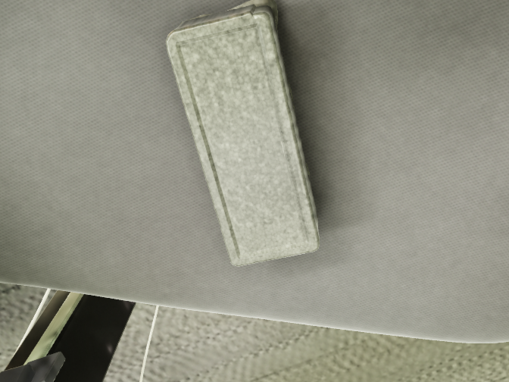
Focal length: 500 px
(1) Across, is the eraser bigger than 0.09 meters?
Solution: No.
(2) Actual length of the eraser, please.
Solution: Around 0.127 meters.
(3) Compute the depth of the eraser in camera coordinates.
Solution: Around 0.233 meters.
